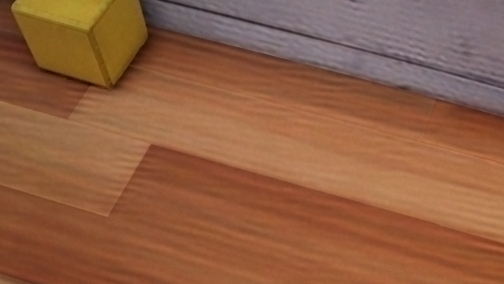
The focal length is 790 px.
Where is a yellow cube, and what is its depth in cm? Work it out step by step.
Pixel: (98, 5)
Opposite edges: (15, 0), (146, 39)
Size in pixels = √((146 − 15)² + (39 − 0)²) = 137 px
Physical size ≈ 4.5 cm
Distance = focal length × physical size / size in pixels = 790 × 4.5 / 137 = 25.9 cm
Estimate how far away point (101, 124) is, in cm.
26.5
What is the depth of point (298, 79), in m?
0.277
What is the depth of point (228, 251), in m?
0.238
